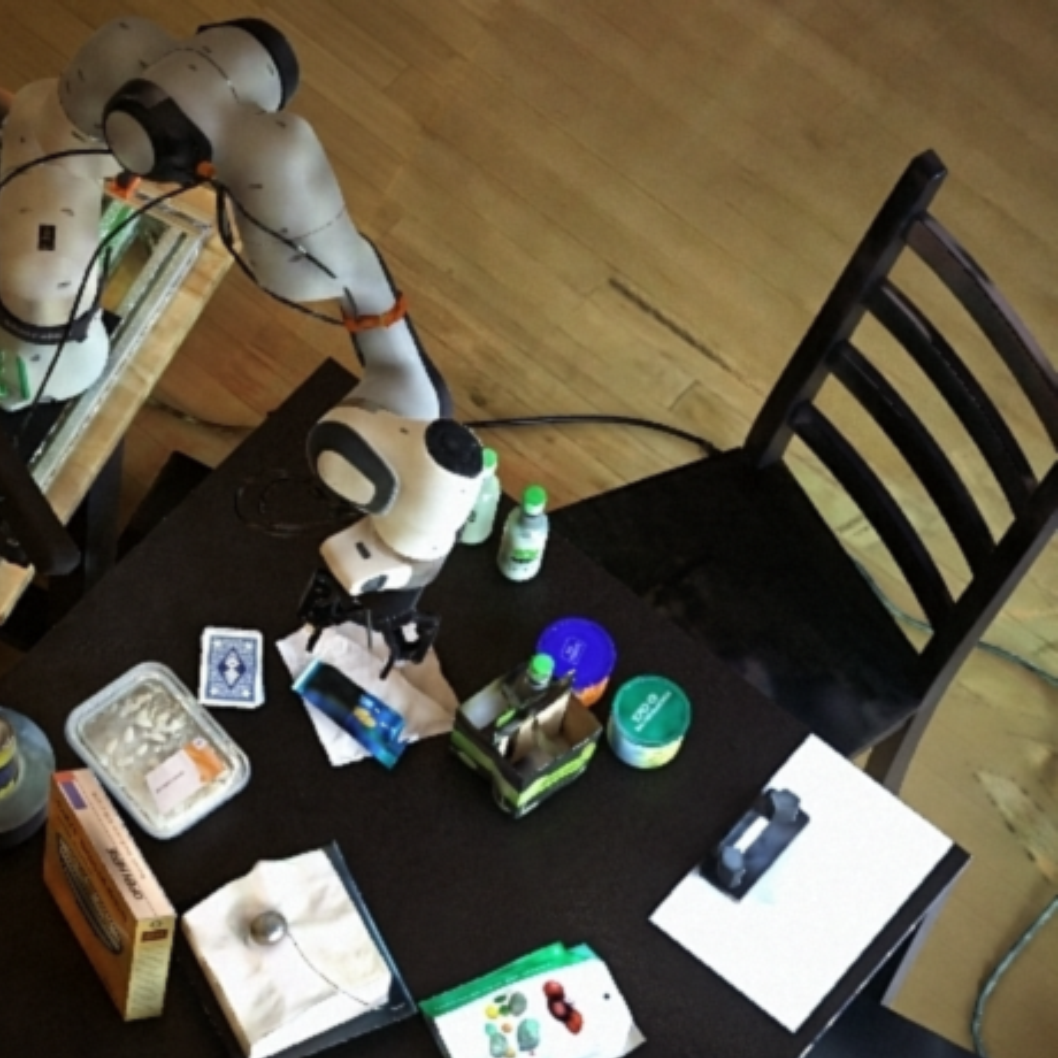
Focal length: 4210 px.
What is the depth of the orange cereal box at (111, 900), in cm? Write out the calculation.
Physical size ≈ 25.1 cm
Opposite edges: (48, 791), (164, 991)
Size in the image = sqrt((164 - 48)^2 + (991 - 791)^2) = 231 px
Depth = focal length * physical size / size in the image = 4210 * 25.1 / 231 = 457.5 cm
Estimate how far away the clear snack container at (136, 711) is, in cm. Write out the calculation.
Physical size ≈ 18.5 cm
Opposite edges: (103, 688), (210, 811)
Size in the image = sqrt((210 - 103)^2 + (811 - 688)^2) = 163 px
Depth = focal length * physical size / size in the image = 4210 * 18.5 / 163 = 477.8 cm
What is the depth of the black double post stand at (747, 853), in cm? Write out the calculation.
Physical size ≈ 13.8 cm
Opposite edges: (715, 890), (797, 796)
Size in the image = sqrt((797 - 715)^2 + (890 - 796)^2) = 125 px
Depth = focal length * physical size / size in the image = 4210 * 13.8 / 125 = 464.8 cm
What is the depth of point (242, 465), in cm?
481.9
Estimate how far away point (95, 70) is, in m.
4.22
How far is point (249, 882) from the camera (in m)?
4.49
